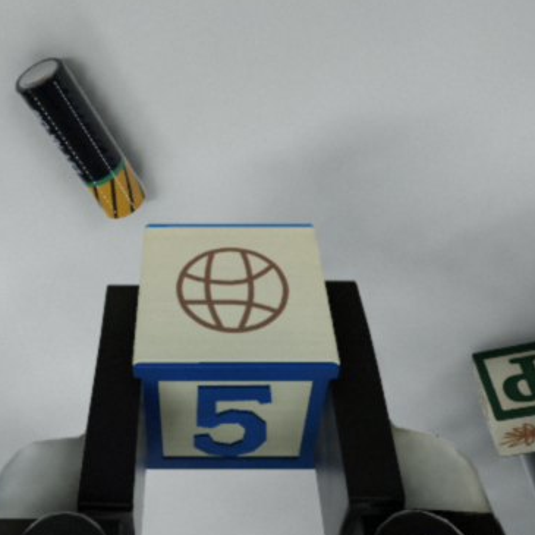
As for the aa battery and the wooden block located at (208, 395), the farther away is the aa battery.
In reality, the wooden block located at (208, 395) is 1 inch wide.
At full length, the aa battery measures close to 2 inches.
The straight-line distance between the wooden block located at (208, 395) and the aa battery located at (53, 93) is 4 inches.
